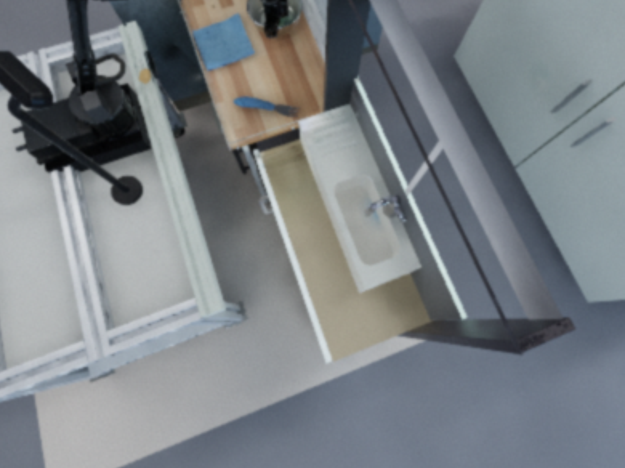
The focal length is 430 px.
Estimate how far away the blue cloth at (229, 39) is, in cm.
94.8
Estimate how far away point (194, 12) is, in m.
0.977
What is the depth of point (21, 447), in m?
1.150
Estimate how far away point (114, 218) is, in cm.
86.7
